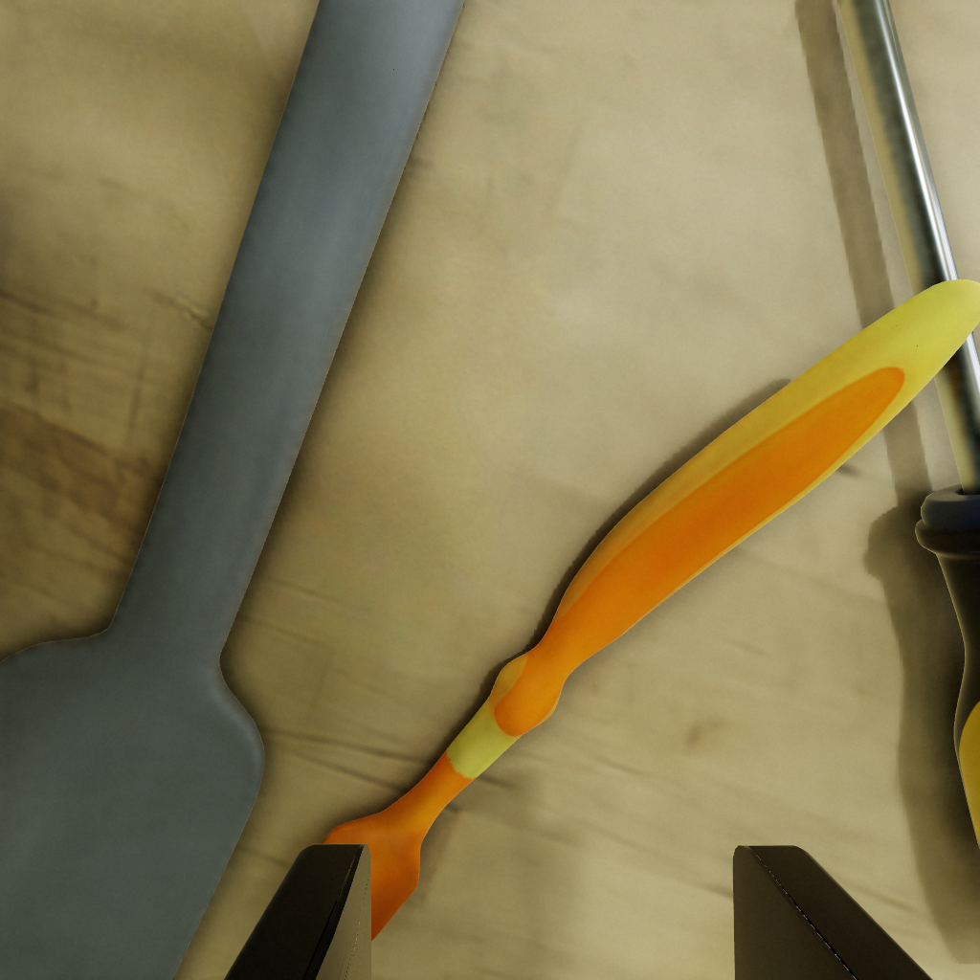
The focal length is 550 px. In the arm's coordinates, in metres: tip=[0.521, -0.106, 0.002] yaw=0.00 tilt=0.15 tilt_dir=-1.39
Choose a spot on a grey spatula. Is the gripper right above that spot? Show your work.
Grey spatula: at (144, 815)
Spot straight below the gripper: (518, 725)
Error right in the image ≈ -0.071 m
Error up in the image ≈ -0.020 m
Image right, in the arm's axes = (cos(yaw), sin(yaw)) = (cos(0.00), sin(0.00)) = (1.000, 0.000)
Image up, in the arm's axes = (-sin(yaw), cos(yaw)) = (0.000, 1.000)
Move = error right · image right + error up · image up = -0.071 · (1.000, 0.000) + (-0.020) · (0.000, 1.000) = (-0.071, -0.020) m
Target = tip + move = (0.521, -0.106) + (-0.071, -0.020) = (0.450, -0.126) m
Distance to move = √((-0.071)² + (-0.020)²) = 0.074 m
Lined up (within 0.02 m)? 0.074 ≥ 0.02, so no
